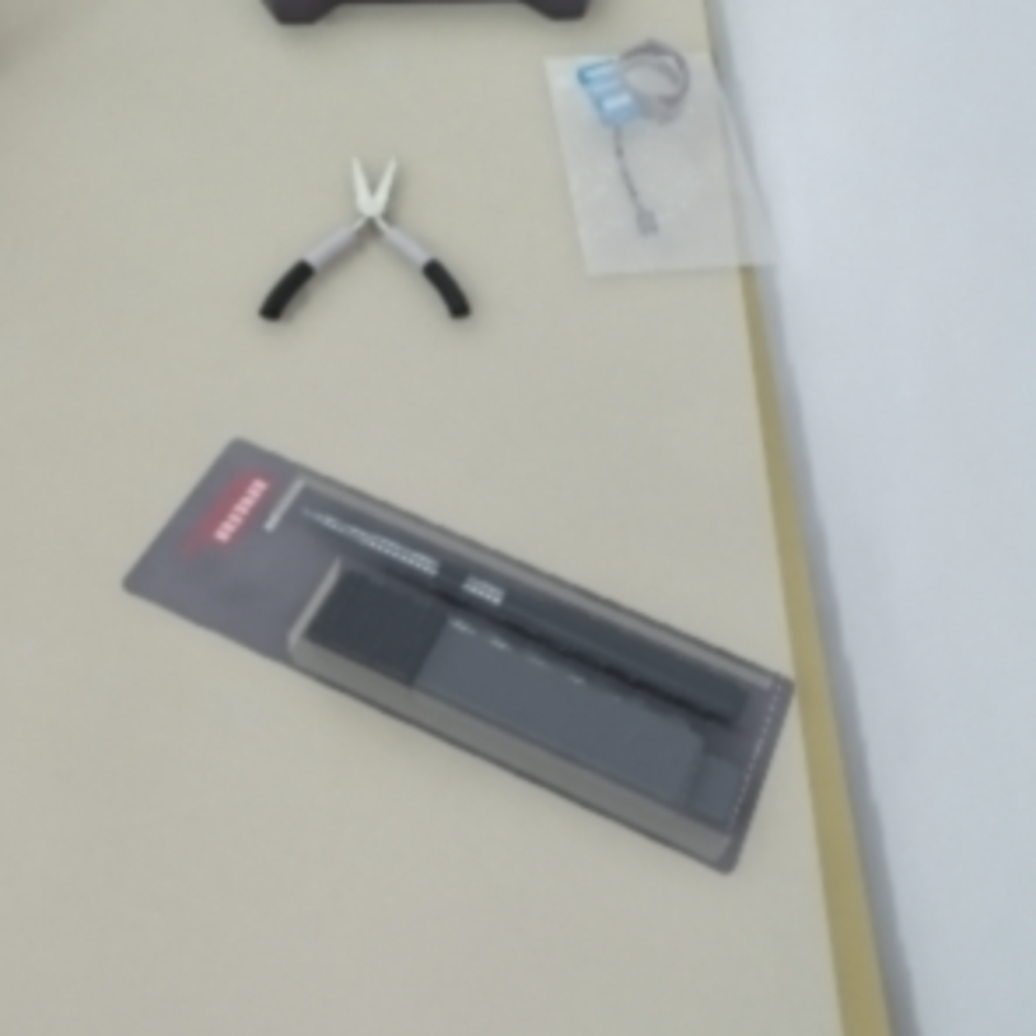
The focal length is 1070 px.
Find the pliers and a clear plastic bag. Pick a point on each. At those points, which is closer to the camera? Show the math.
Pliers: pixel (281, 295), depth ≈ 54.8 cm
Clear plastic bag: pixel (628, 211), depth ≈ 60.8 cm
Comparison: 54.8 < 60.8
Closer to the camera: pliers
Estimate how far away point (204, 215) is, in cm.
58.8
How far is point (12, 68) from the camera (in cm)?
64.1
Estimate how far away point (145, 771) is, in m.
0.420
